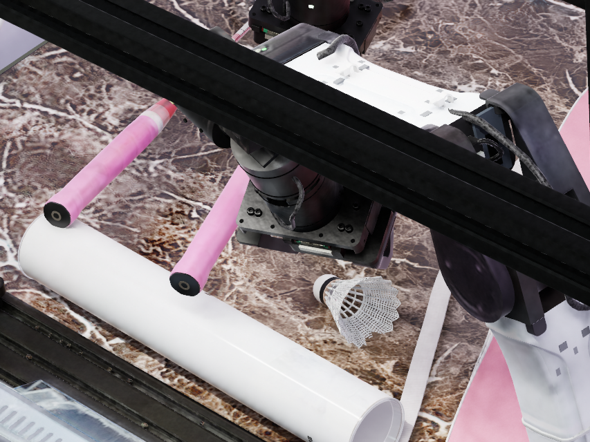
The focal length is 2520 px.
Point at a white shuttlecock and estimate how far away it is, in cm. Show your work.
Pixel: (334, 291)
Edge pixels: (334, 318), (389, 280)
Size in pixels = √((389 − 334)² + (318 − 280)²) = 67 px
Actual size ≈ 5.7 cm
Distance = focal length × actual size ÷ size in pixels = 2520 × 5.7 ÷ 67 = 214.4 cm
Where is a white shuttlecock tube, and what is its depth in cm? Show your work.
Pixel: (232, 358)
Edge pixels: (179, 365), (217, 298)
Size in pixels = √((217 − 179)² + (365 − 298)²) = 77 px
Actual size ≈ 6.4 cm
Distance = focal length × actual size ÷ size in pixels = 2520 × 6.4 ÷ 77 = 209.5 cm
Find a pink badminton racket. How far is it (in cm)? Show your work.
Pixel: (187, 277)
Edge pixels: (202, 224), (228, 240)
Size in pixels = √((228 − 202)² + (240 − 224)²) = 31 px
Actual size ≈ 2.6 cm
Distance = focal length × actual size ÷ size in pixels = 2520 × 2.6 ÷ 31 = 211.4 cm
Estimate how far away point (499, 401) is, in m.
2.019
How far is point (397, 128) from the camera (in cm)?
119.1
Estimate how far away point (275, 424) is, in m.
2.065
